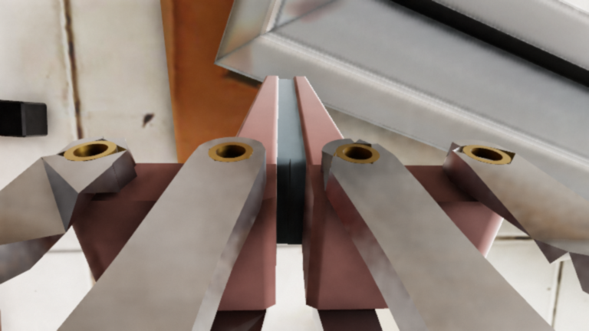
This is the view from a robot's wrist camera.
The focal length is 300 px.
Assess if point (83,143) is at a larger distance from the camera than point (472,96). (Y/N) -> N
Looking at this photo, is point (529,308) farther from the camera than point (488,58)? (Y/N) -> N
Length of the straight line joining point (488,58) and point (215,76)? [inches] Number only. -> 5.1
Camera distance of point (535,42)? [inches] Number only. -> 5.0
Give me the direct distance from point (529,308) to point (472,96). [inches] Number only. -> 5.6
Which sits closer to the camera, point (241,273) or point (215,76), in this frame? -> point (241,273)
